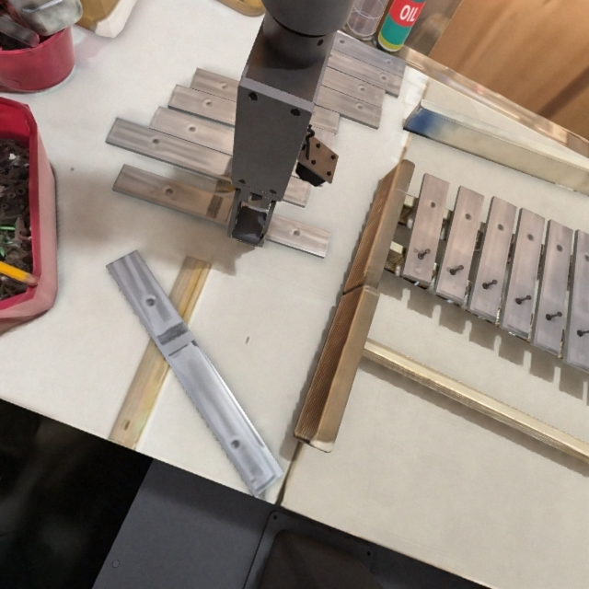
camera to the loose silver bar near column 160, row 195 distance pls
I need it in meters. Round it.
~0.39 metres
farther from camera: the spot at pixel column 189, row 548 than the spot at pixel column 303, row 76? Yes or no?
Yes
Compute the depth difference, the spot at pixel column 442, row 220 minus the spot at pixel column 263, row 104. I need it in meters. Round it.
~0.21 metres
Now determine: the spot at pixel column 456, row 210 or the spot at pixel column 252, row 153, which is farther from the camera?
The spot at pixel column 456, row 210
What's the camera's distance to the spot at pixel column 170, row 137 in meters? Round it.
~0.41 metres
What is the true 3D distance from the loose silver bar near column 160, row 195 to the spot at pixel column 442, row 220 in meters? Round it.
~0.31 metres
